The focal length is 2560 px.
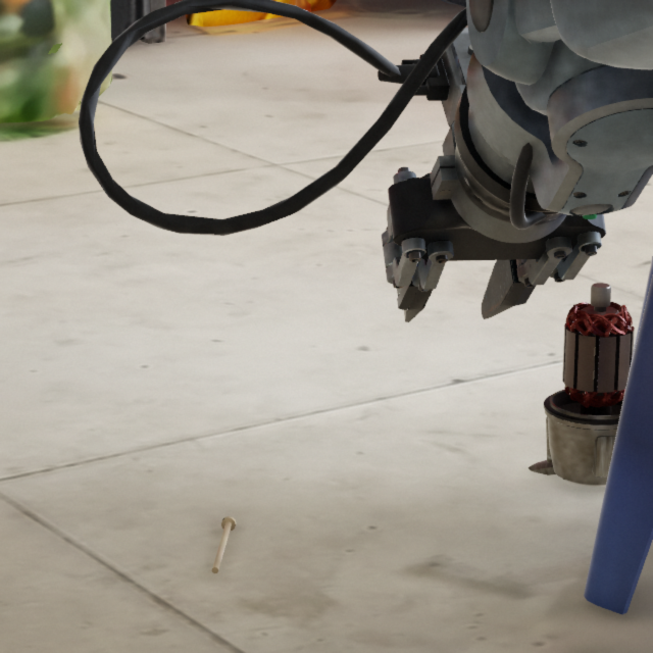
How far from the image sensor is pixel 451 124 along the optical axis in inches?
41.60

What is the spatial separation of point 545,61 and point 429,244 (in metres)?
0.20

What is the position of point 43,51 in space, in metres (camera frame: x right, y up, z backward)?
(-0.258, 0.250, -2.329)

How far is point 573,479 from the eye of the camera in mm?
1478

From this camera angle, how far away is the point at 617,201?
0.95 meters

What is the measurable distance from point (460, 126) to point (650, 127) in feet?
0.45

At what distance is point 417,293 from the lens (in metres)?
1.14

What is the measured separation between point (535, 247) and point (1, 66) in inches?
50.09

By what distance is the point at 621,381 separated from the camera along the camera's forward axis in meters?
1.46

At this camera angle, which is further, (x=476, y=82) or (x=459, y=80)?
(x=459, y=80)

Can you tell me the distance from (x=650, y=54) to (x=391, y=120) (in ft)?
0.50

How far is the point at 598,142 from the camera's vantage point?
2.932ft

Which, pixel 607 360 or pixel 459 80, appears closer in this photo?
pixel 459 80

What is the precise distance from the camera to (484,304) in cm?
119.7

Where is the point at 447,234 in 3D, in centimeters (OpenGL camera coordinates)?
(5.1, 3.9, -108.1)

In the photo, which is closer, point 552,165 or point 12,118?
point 552,165

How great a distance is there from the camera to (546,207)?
0.95m
